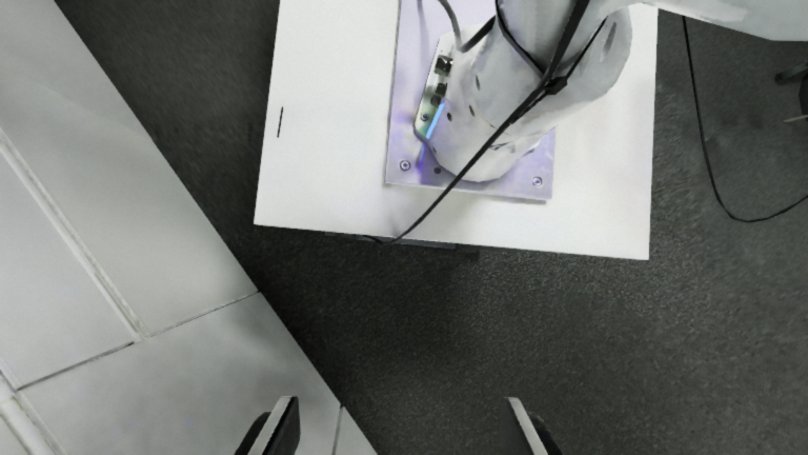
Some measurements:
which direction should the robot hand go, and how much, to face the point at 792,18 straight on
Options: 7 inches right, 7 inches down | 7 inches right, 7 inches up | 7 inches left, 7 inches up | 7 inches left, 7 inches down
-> 7 inches right, 7 inches up
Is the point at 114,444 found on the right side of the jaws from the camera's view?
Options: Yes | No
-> No
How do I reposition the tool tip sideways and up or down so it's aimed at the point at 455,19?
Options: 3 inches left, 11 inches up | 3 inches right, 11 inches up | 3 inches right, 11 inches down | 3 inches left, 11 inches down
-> 3 inches right, 11 inches up
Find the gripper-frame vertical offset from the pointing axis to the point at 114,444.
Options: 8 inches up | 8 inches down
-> 8 inches down
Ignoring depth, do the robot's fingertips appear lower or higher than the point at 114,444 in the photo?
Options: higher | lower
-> higher
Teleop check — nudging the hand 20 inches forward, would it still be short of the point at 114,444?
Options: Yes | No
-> No
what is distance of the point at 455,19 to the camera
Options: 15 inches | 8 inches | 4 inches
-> 15 inches
